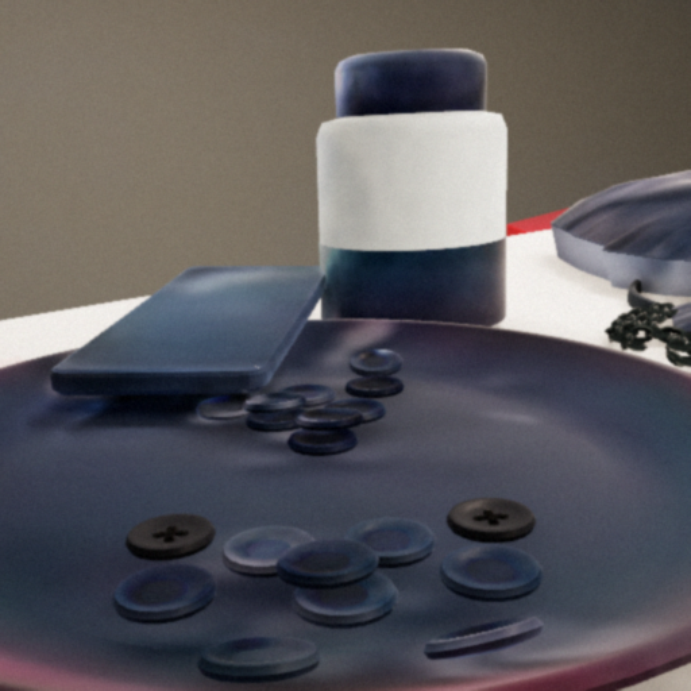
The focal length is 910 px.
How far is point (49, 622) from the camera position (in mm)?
167

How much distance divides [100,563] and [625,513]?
0.12 meters

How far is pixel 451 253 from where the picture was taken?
1.216 feet

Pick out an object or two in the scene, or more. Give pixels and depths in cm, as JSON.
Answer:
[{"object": "button", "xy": [498, 567], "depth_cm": 17.5}, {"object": "blue phone", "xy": [186, 342], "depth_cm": 30.5}, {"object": "cylindrical container", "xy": [415, 91], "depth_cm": 36.3}]

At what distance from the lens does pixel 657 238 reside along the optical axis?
446 millimetres

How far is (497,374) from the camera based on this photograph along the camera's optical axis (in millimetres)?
307

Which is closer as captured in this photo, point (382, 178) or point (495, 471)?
point (495, 471)

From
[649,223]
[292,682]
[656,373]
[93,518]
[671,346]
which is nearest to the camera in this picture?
[292,682]

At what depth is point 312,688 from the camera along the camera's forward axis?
142 millimetres

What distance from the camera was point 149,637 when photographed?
161mm

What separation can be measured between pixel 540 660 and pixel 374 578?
4.0 centimetres

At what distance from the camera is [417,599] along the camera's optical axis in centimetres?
16.9

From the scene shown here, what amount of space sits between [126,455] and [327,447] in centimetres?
5.8

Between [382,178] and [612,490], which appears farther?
[382,178]

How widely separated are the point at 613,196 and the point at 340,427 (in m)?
0.33

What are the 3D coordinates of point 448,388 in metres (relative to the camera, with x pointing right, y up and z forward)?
(0.035, -0.014, 0.303)

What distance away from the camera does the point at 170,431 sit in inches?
10.74

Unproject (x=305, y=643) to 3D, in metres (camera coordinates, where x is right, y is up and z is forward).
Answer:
(-0.007, -0.049, 0.149)
